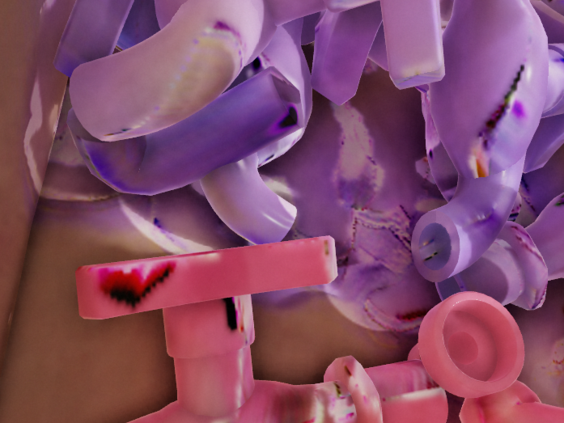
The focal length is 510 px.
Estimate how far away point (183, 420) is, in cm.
10.2
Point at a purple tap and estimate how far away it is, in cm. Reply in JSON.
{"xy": [481, 100], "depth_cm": 11.5}
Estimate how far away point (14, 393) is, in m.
0.117
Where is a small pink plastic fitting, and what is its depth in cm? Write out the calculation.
Position in the image: (488, 359)
Opposite edges: (428, 311), (514, 380)
Apparent size = √((514 − 428)² + (380 − 311)²) = 110 px
True size ≈ 2.5 cm
Depth = focal length × true size / apparent size = 510 × 2.5 / 110 = 11.6 cm
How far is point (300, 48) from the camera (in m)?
0.137
